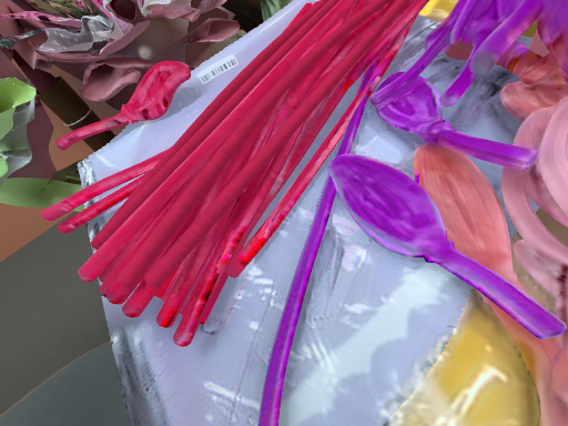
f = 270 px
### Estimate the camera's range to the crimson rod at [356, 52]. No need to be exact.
Around 16 cm

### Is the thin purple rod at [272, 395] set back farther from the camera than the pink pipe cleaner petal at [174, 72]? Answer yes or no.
No

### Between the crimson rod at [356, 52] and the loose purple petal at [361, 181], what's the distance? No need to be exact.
Around 9 cm

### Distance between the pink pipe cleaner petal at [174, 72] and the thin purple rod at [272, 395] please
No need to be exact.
Around 23 cm

